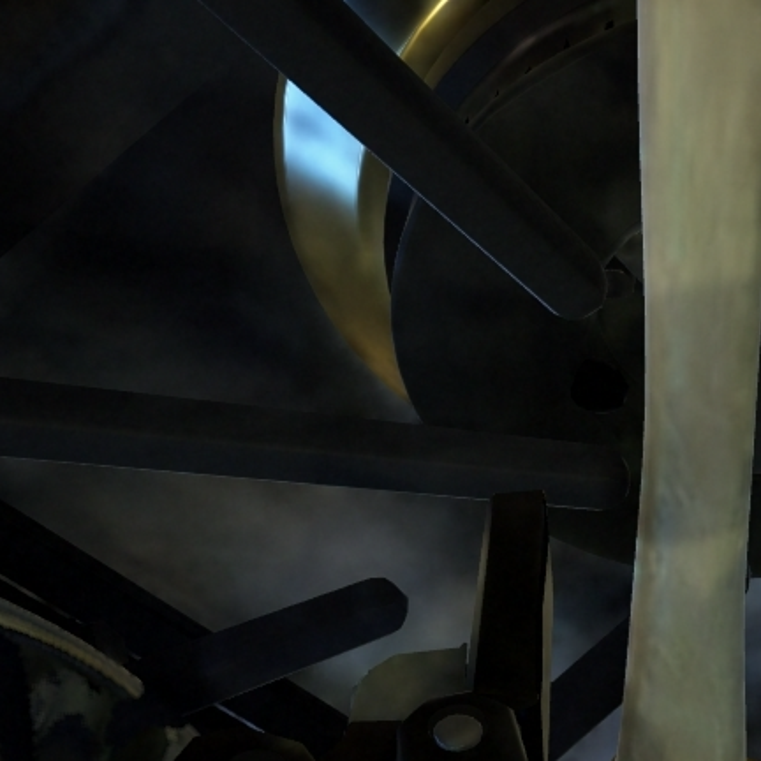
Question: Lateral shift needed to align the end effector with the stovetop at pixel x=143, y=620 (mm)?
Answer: 92 mm to the left

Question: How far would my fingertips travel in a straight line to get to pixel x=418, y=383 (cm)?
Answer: About 6.9 cm

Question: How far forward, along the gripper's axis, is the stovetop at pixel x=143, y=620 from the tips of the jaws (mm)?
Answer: About 60 mm

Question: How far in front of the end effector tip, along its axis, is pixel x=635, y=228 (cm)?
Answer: About 4.9 cm

